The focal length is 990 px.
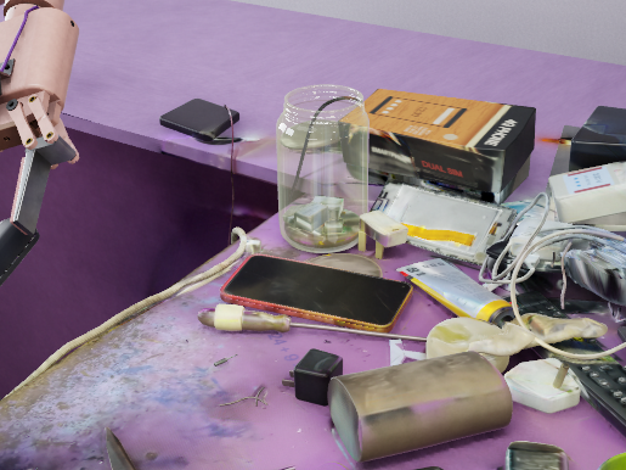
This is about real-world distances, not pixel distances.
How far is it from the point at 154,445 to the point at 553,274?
1.281 ft

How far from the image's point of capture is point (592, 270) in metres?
0.862

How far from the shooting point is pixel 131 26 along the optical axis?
64.32 inches

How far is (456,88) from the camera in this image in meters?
1.331

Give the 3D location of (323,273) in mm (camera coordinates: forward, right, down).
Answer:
(932, 10, 36)

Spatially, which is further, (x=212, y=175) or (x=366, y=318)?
(x=212, y=175)

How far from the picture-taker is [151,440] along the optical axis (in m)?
0.738

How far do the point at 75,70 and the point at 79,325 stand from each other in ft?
1.601

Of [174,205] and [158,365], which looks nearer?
[158,365]

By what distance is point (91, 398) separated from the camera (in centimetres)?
78.3

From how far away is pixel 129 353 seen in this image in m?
0.838

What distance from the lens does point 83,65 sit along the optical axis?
145.4cm

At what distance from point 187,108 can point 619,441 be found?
0.707 m

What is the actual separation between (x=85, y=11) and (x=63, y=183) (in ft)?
1.239

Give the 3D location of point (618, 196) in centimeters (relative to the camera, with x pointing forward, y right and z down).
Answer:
(94.7, 28.6, -3.6)

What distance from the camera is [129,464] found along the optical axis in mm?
705

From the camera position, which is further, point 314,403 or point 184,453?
point 314,403

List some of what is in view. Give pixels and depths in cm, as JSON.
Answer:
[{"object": "black smartphone", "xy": [268, 285], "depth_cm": 91.6}, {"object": "black flat box", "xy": [207, 115], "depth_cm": 122.6}, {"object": "brown cylinder", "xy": [468, 390], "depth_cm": 72.1}, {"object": "clear glass jar", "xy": [334, 112], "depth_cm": 91.6}]
